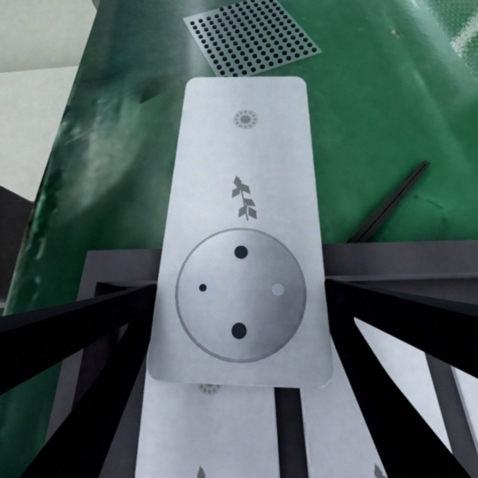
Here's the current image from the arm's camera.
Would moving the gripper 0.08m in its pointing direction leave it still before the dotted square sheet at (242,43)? yes
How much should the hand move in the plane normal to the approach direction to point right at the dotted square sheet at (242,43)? right 0.003m / up 0.185m
